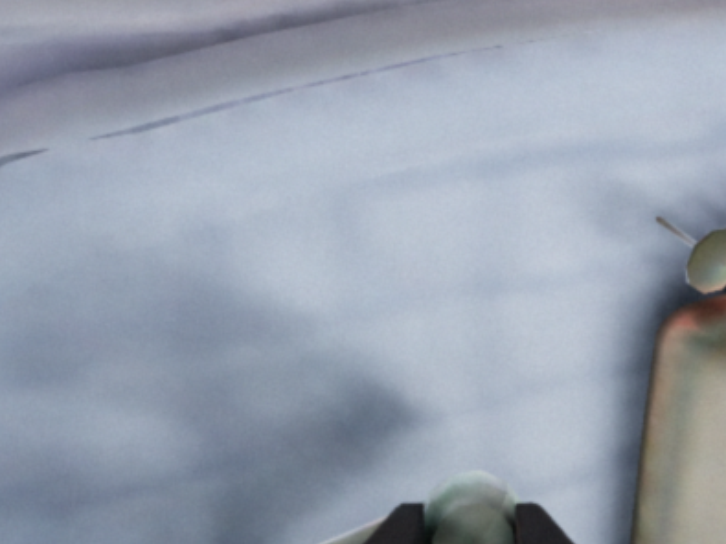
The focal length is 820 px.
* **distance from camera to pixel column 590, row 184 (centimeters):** 12.3
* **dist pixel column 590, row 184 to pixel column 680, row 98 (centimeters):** 2.0
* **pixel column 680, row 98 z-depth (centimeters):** 12.3
